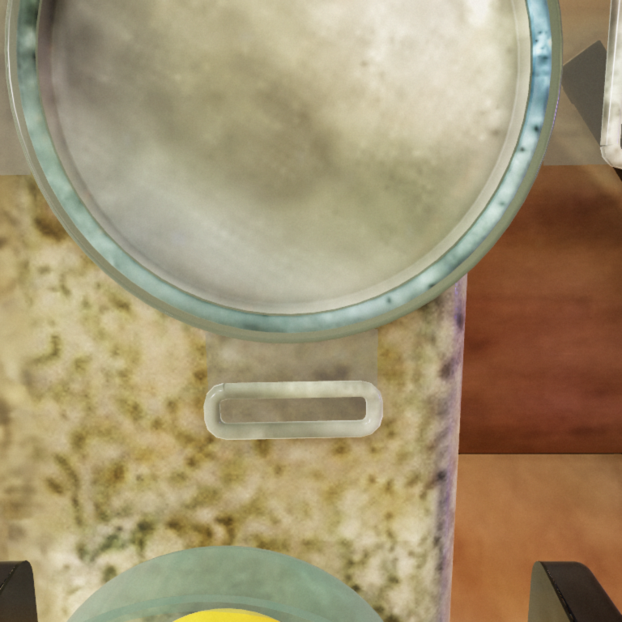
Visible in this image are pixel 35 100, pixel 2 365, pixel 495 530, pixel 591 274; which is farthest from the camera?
pixel 591 274

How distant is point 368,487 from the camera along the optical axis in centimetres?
20.4

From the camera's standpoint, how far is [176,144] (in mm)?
170

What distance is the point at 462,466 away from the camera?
0.961 m

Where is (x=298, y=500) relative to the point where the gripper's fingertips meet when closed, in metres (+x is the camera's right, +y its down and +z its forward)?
(0.000, 0.018, 0.108)

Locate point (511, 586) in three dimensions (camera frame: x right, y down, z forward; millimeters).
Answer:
(211, 291, 679)

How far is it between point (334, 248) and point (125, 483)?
10.0 cm

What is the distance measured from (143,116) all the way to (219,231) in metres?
0.035

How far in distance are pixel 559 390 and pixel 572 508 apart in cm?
29.2

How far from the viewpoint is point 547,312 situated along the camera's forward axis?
1.065m

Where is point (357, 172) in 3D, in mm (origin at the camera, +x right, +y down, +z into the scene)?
(12, -37, 172)

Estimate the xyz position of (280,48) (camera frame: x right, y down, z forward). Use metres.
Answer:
(-0.008, -0.067, 0.165)

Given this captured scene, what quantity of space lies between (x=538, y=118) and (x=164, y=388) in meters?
0.130

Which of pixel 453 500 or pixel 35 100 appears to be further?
pixel 453 500

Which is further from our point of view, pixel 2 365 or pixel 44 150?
pixel 2 365

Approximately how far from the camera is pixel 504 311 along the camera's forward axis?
1064 millimetres

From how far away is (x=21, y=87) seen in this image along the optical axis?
0.163 metres

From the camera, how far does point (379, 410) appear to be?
18.1 cm

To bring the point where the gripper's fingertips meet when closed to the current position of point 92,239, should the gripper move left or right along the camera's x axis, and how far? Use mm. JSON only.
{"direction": "left", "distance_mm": 54}

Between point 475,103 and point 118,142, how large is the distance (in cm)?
9.4

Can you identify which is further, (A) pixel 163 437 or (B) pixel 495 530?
(B) pixel 495 530

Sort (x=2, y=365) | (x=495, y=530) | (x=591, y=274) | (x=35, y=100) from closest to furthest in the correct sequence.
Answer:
(x=35, y=100), (x=2, y=365), (x=495, y=530), (x=591, y=274)

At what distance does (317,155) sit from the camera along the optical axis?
17.1cm

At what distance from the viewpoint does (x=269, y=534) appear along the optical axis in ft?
0.678

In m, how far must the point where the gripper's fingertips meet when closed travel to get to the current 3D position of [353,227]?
0.103

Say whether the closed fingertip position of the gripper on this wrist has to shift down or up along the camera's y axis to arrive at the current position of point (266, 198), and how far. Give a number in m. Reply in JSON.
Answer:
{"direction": "up", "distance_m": 0.072}

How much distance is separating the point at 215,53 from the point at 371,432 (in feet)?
0.360
